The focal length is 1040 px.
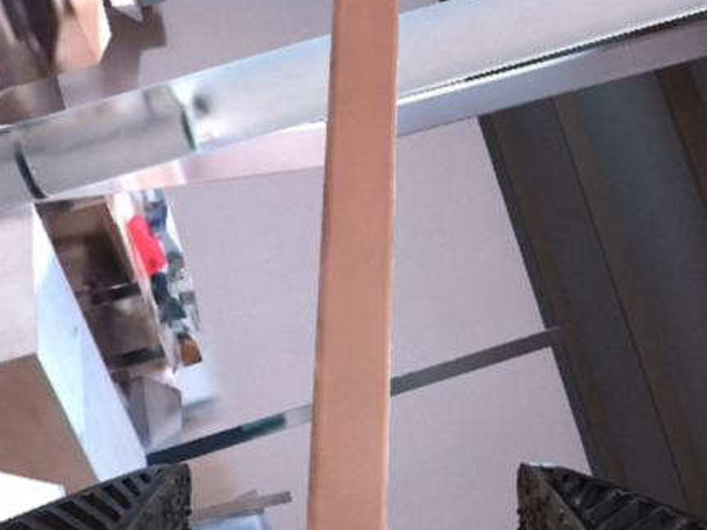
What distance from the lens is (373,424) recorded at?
17.5 centimetres

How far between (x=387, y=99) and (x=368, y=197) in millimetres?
21

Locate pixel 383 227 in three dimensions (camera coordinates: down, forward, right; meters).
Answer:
(-0.007, 0.188, 0.005)

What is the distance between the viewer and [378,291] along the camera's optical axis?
0.601 feet

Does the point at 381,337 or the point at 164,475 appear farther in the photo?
the point at 381,337

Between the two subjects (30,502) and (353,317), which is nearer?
(353,317)

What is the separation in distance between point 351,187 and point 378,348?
31 mm

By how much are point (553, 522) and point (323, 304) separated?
0.204ft

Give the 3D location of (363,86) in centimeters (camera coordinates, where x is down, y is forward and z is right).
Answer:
(-3.4, 19.8, 0.2)

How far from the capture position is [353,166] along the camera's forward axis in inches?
7.53

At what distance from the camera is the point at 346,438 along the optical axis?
173 millimetres

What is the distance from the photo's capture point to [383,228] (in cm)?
18.8

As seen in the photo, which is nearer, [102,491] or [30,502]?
[102,491]

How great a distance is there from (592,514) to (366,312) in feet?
0.207

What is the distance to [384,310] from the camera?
182 mm

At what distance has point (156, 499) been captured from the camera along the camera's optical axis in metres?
0.134

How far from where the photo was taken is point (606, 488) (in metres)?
0.136
